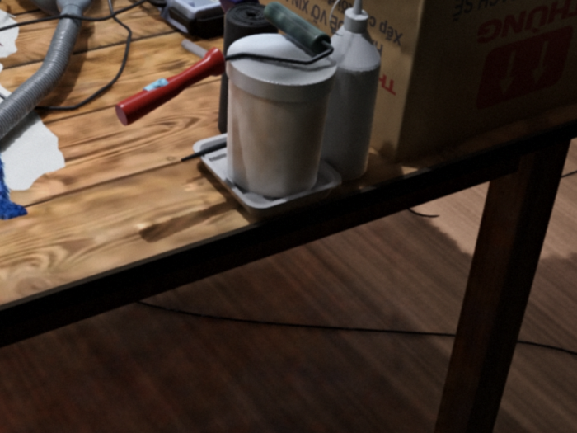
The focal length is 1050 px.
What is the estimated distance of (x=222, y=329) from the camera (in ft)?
6.959

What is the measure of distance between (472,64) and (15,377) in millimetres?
1107

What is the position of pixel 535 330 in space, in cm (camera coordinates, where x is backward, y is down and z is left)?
(-220.0, 23.3, -50.3)

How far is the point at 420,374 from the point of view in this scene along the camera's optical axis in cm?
206.3

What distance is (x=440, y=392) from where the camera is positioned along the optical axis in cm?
202.7

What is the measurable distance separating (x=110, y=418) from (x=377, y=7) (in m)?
0.987

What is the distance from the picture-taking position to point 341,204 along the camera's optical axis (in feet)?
4.133

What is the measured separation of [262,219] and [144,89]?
0.211 m

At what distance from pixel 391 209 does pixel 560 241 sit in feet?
3.787

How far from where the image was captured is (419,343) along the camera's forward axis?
2.137m

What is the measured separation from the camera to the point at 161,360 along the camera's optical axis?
2032mm

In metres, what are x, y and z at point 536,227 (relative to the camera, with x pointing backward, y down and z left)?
(-1.598, 0.016, -0.367)

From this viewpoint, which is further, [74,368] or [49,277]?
[74,368]

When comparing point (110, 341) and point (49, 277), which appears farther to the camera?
point (110, 341)

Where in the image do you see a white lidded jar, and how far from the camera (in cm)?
(279,152), 117.5 cm

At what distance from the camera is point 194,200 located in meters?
1.225

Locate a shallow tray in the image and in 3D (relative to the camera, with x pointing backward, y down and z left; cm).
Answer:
(218, 165), at (-126.0, -6.2, 8.5)

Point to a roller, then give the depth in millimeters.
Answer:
[319,37], 1167 millimeters

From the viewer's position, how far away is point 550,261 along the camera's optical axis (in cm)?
239.8

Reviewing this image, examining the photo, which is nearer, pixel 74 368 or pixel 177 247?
pixel 177 247
